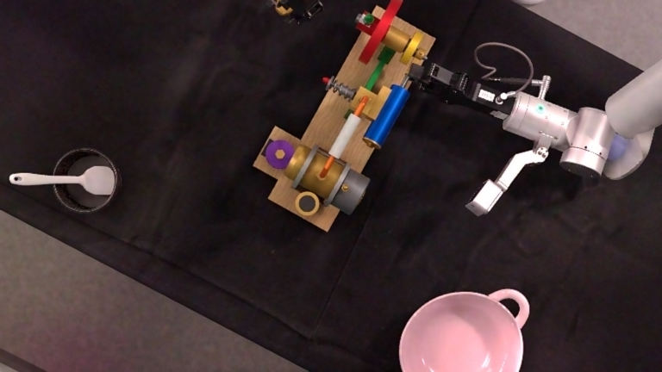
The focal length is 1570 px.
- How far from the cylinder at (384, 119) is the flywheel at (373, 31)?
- 0.12 meters
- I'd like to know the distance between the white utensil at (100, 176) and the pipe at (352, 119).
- 0.37 meters
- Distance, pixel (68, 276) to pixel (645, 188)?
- 1.18 meters
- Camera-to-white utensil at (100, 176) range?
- 2.16 meters
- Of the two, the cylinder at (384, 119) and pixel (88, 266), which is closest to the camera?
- The cylinder at (384, 119)
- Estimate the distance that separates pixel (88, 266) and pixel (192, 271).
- 0.78 meters
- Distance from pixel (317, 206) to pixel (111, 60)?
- 0.40 meters
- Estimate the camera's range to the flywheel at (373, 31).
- 2.11 meters
